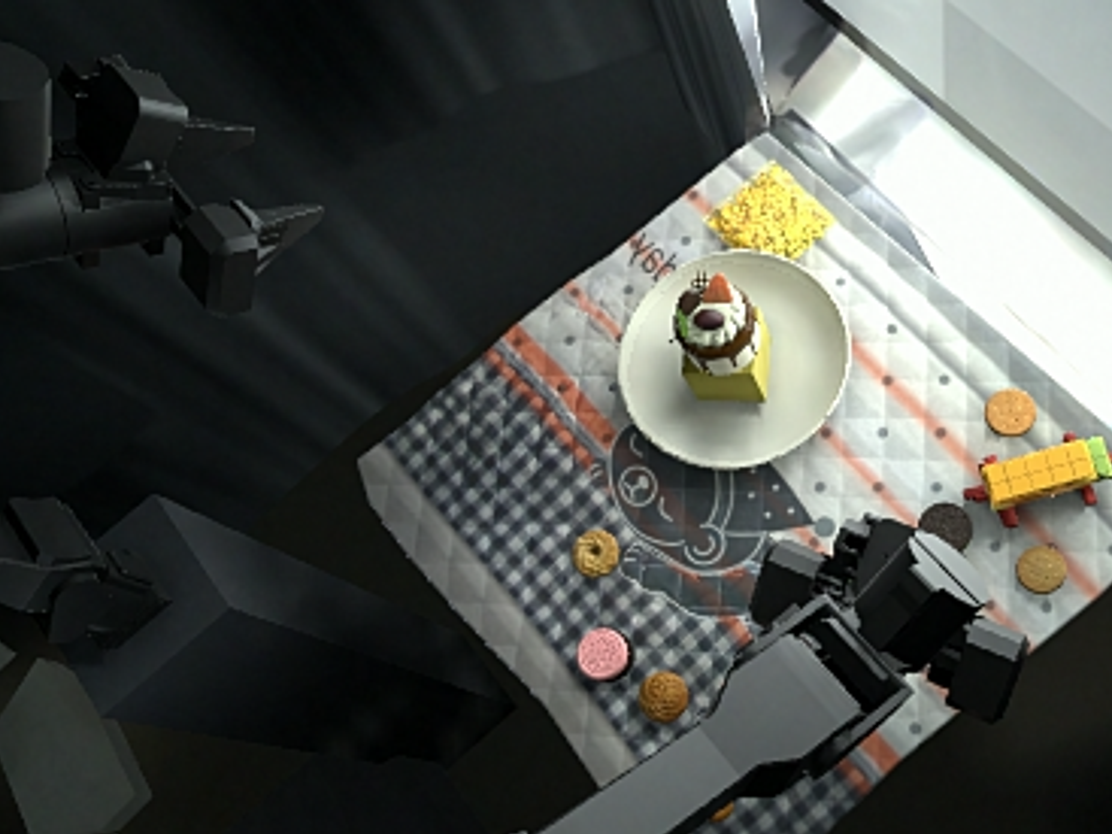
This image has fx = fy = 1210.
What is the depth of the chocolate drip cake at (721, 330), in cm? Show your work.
Physical size ≈ 7.5 cm
Edges: (681, 294), (750, 357)
Apparent size = √((750 - 681)² + (357 - 294)²) = 93 px
Distance = focal length · physical size / apparent size = 1210 · 7.5 / 93 = 97.6 cm
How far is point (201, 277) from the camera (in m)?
0.737
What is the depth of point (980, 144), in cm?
108.0
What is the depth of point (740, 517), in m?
0.987
